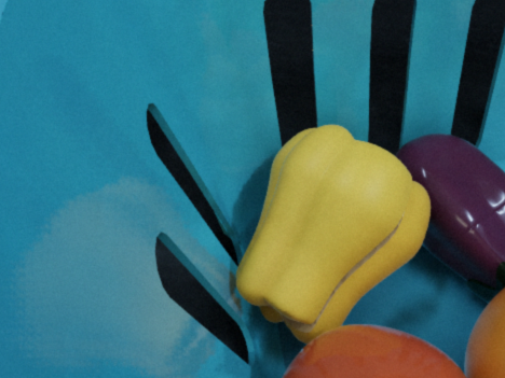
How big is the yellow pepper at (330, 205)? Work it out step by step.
Physical span ≈ 5.2 cm
Opposite edges: (287, 317), (356, 140)
Span in pixels = √((356 - 287)² + (317 - 140)²) = 190 px
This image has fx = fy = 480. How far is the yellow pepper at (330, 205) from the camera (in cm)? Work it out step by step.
Depth = focal length × physical span / span in pixels = 480 × 5.2 / 190 = 13.1 cm
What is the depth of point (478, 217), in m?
0.146
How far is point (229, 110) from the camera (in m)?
0.151
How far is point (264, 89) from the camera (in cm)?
15.1
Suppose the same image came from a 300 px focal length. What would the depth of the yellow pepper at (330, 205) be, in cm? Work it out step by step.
Depth = focal length × physical span / span in pixels = 300 × 5.2 / 190 = 8.2 cm
